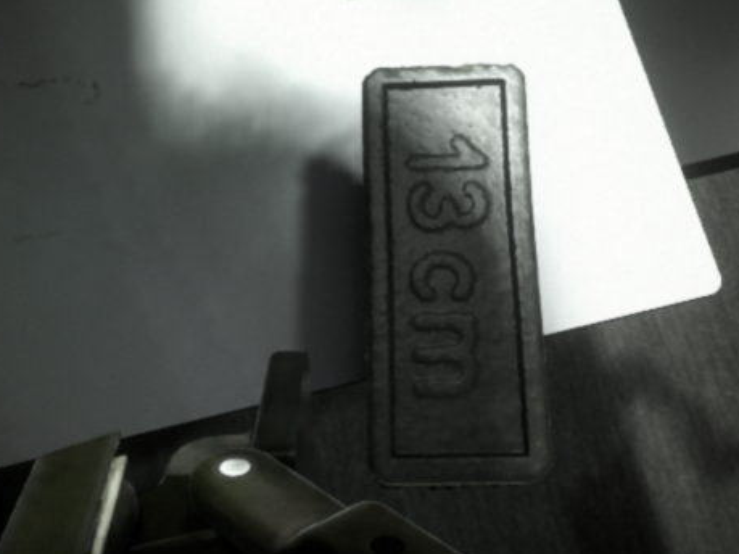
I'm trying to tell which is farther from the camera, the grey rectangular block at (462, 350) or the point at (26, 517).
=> As for the grey rectangular block at (462, 350) and the point at (26, 517), the farther away is the grey rectangular block at (462, 350).
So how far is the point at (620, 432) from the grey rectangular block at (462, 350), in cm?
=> The straight-line distance between the point at (620, 432) and the grey rectangular block at (462, 350) is 104.9 centimeters.
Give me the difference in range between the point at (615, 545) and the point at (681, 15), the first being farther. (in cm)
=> Seen from the camera, the point at (615, 545) lies further off than the point at (681, 15) by about 81.0 centimeters.
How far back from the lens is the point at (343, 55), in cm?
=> The point at (343, 55) has a depth from the camera of 30.0 centimeters.
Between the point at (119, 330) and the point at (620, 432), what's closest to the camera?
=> The point at (119, 330) and the point at (620, 432) differ in depth, and the closer of them is the point at (119, 330).
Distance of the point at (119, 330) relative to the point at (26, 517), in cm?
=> Taking depth into account, the point at (26, 517) and the point at (119, 330) are 18.3 centimeters apart.
